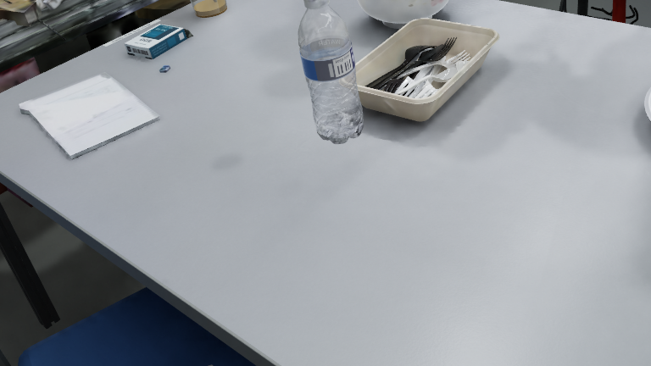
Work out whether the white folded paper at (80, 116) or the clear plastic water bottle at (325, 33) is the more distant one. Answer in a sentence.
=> The white folded paper is further away.
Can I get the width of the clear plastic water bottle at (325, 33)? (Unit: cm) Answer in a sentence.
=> I'd estimate 6.2 cm.
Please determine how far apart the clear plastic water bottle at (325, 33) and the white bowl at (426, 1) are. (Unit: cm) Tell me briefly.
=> approx 33.8 cm
